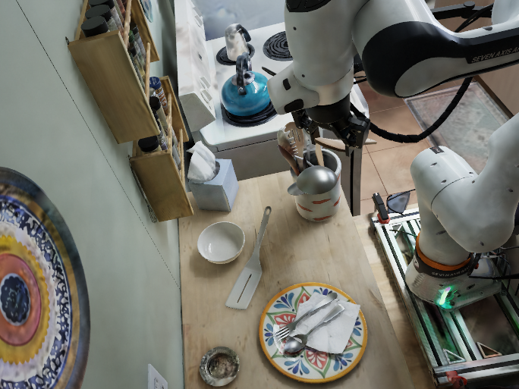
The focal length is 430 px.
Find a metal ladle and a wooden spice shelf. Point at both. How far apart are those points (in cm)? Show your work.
Metal ladle: at (316, 180), depth ≈ 102.6 cm
Wooden spice shelf: at (123, 106), depth ≈ 89.5 cm
Difference in the image plane ≈ 44.6 cm
Depth difference = 102.6 − 89.5 = 13.1 cm
Total distance = √(difference in the image plane² + depth difference²) = √(44.6² + 13.1²) = 46.5 cm
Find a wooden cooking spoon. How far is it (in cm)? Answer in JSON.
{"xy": [325, 142], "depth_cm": 81.0}
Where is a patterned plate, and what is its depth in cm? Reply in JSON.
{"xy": [312, 368], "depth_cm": 103.5}
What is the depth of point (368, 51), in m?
0.536
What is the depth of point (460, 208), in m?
0.816
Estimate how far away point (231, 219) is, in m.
1.392
